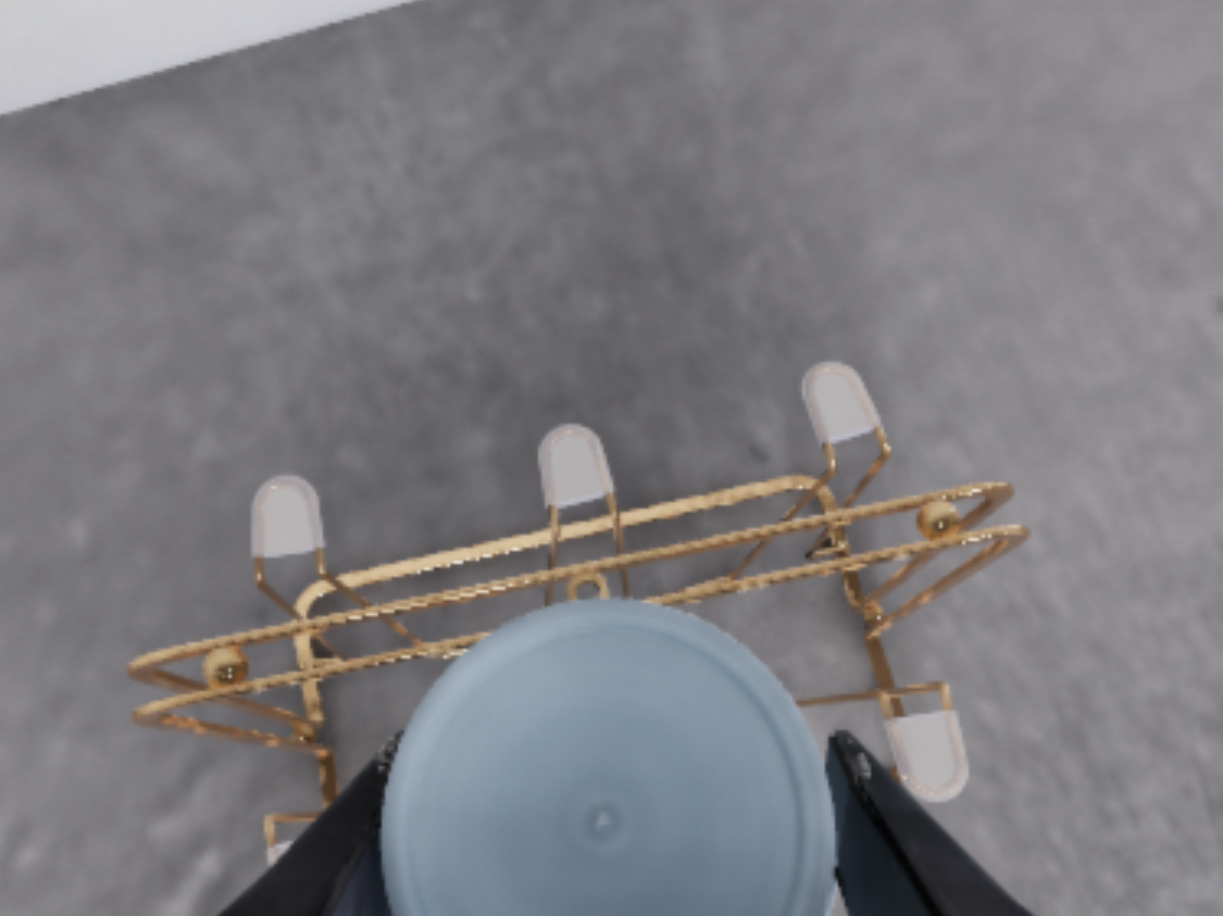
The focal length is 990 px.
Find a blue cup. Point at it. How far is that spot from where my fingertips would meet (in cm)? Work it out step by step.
Where the fingertips would meet: at (621, 769), depth ~ 15.3 cm
Blue cup: at (591, 797), depth ~ 12.6 cm
Forward = object depth - fingertip depth = 12.6 - 15.3 = -2.7 cm
Right of the fingertips ~ -0.4 cm
Down from the fingertips ~ -0.4 cm
Straight-line distance = sqrt(forward**2 + right**2 + down**2) = sqrt((-2.7)**2 + (-0.4)**2 + (-0.4)**2) = 2.8 cm
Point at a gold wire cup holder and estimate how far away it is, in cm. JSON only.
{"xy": [569, 471], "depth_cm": 28.4}
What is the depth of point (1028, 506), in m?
0.43
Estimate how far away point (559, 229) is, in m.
0.47
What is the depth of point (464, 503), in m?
0.43
